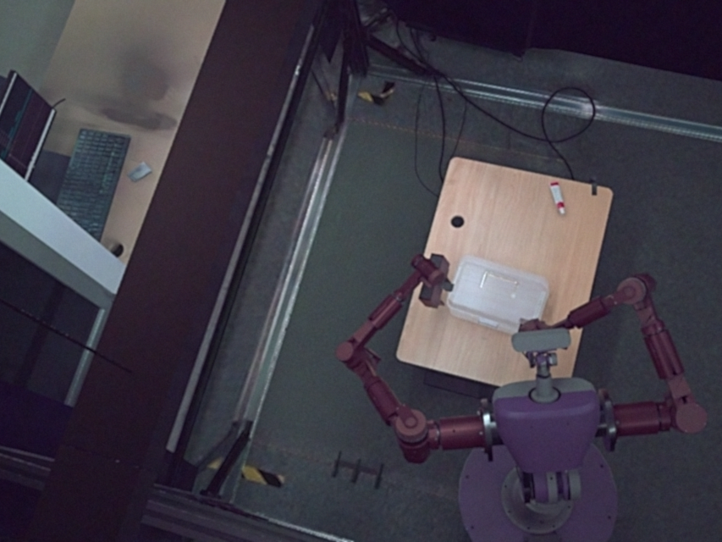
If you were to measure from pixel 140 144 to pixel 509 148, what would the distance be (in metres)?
1.600

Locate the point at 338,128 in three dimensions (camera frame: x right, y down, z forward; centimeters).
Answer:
(-9.9, -63.8, 411.1)

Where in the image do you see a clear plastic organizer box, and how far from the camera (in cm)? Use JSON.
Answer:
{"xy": [507, 303], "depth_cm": 304.2}

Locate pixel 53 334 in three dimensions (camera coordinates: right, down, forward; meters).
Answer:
(-0.920, 0.191, 2.740)

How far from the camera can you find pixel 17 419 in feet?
7.121

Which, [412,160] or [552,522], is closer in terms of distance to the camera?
[552,522]

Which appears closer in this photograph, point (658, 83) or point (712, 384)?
point (712, 384)

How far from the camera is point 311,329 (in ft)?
12.830

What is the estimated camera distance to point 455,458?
3.680 m

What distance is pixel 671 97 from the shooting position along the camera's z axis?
4034 millimetres

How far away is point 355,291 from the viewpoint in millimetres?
3938

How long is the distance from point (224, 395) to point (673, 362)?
2007 millimetres

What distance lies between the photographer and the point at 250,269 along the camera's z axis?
4025mm

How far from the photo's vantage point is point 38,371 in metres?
2.704

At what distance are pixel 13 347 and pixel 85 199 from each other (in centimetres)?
96.7

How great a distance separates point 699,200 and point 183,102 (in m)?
2.163

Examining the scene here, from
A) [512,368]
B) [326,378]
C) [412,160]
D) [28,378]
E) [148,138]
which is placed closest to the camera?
[28,378]

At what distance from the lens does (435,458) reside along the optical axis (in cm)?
368.9
